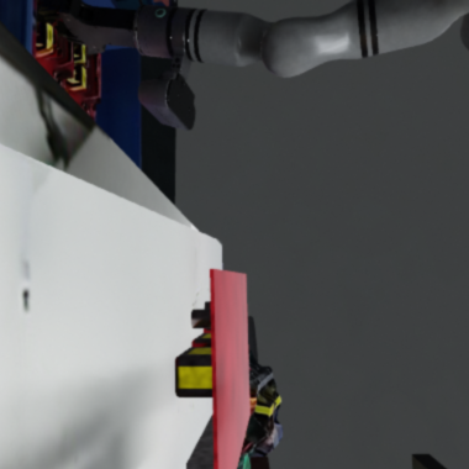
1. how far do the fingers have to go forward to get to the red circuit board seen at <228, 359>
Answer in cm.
7 cm
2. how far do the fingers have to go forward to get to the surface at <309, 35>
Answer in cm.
22 cm
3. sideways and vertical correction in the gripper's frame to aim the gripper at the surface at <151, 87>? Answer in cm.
13 cm left / 29 cm up
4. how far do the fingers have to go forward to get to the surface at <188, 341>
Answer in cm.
11 cm
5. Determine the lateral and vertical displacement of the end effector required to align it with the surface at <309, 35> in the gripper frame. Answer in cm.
3 cm right / 32 cm up
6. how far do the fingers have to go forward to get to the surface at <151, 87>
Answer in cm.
27 cm
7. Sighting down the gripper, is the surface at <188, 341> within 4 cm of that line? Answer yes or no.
No
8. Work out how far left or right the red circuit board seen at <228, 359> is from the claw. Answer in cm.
5 cm left
